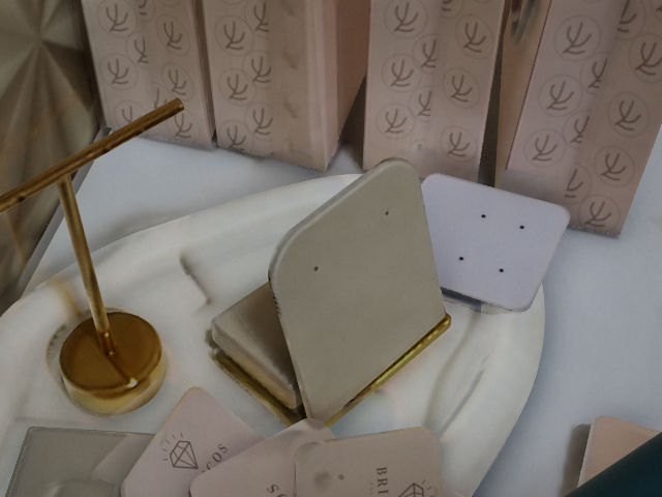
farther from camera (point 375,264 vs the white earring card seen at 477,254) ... The white earring card seen at 477,254
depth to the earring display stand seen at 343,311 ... 32.4 centimeters
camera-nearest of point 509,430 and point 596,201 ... Point 509,430
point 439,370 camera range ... 35.9 centimeters
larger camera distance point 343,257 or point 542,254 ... Point 542,254
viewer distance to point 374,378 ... 34.7 centimeters
